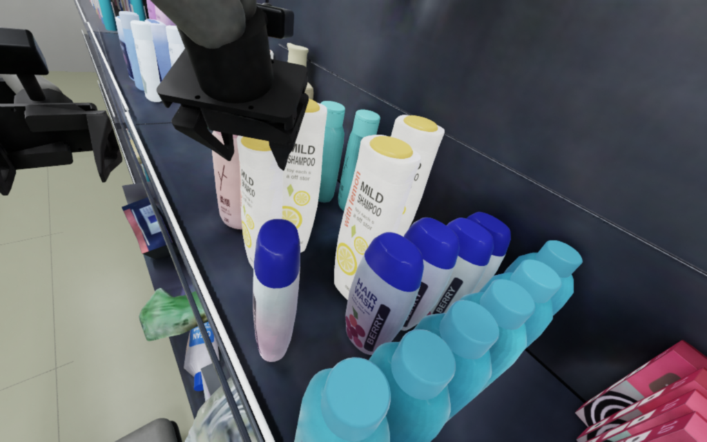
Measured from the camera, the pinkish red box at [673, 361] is 10.1 in away.
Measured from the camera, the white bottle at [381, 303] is 11.0 in away.
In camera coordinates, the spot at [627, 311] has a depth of 11.6 in.
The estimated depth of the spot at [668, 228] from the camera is 10.1 in.
